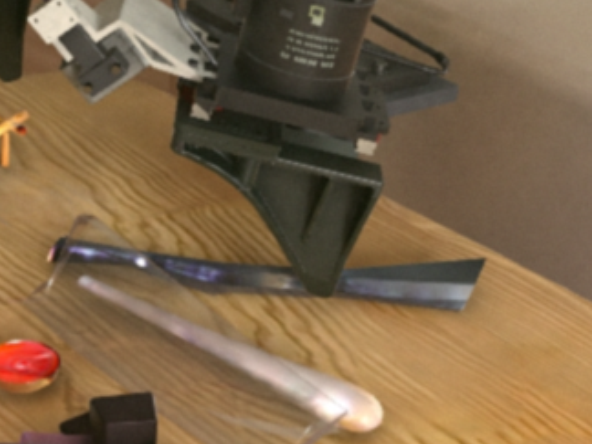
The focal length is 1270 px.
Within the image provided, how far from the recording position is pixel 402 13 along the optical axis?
118.2 centimetres

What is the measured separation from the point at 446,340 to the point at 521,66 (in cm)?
49.8

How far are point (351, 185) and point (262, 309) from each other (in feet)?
0.27

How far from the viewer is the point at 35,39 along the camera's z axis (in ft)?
7.14

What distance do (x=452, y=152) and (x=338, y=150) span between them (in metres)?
0.51

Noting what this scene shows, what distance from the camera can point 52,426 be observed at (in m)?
0.54

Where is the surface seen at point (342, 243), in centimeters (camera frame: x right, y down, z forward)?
(2.3, 1.1, 63.0)

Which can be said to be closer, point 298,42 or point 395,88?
point 298,42

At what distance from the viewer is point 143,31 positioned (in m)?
0.59

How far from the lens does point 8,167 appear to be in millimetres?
764

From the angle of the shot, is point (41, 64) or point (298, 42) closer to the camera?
point (298, 42)

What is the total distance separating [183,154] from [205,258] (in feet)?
0.37

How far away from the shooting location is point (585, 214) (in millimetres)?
1054

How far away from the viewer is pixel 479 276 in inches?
27.46

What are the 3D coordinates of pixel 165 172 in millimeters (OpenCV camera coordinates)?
(-80, -30, 776)

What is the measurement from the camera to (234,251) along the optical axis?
0.70m

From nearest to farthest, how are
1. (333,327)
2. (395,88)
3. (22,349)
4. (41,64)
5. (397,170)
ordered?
(22,349), (333,327), (395,88), (397,170), (41,64)
